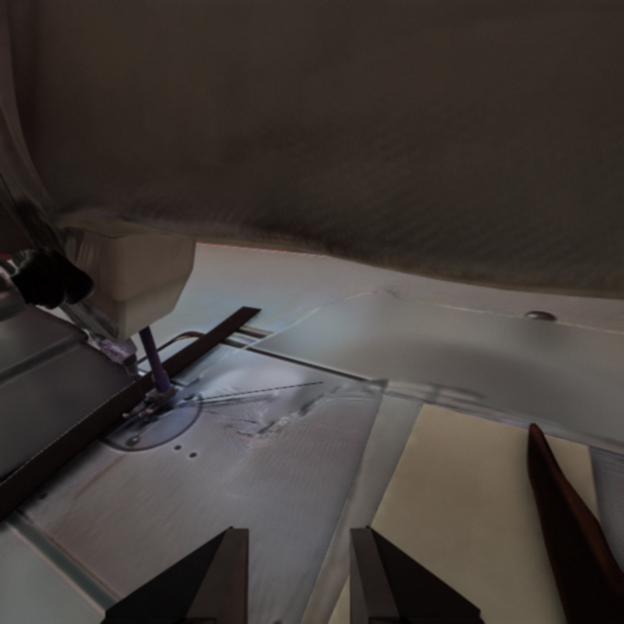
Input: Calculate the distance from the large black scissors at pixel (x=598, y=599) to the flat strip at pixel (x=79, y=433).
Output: 10.7 in
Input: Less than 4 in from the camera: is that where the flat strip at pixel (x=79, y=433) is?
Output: No
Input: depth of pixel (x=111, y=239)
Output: 5.9 in
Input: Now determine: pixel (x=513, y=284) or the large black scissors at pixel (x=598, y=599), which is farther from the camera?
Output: The large black scissors at pixel (x=598, y=599)
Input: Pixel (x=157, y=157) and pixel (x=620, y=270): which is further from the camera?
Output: Pixel (x=157, y=157)
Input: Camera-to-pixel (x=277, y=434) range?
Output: 9.2 in
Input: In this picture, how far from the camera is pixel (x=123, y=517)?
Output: 7.5 in
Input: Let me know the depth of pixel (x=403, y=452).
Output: 8.0 in
